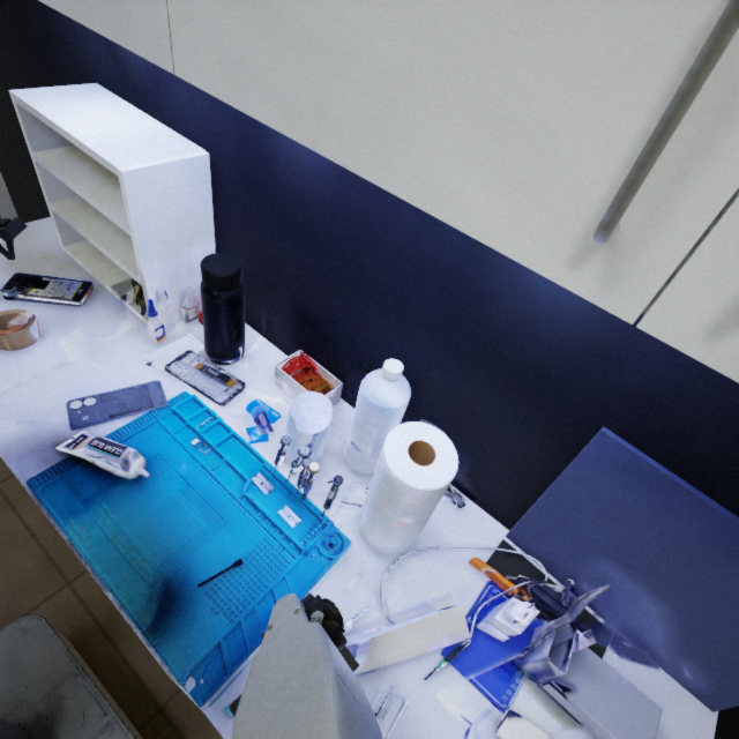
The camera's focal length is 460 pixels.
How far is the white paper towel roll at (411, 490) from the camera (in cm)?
67.0
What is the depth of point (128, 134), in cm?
87.1
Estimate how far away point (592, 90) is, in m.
0.224
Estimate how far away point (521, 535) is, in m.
0.803
